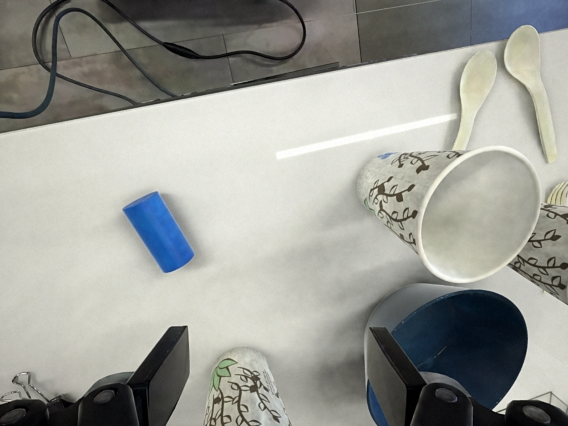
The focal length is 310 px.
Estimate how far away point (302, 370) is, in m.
0.341
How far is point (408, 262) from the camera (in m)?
0.330
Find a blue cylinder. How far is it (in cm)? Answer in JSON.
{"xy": [160, 229], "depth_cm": 23.5}
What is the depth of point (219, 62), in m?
1.007
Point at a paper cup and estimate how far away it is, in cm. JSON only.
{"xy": [466, 236], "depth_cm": 23.5}
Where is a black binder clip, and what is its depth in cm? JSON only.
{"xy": [58, 404], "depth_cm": 28.0}
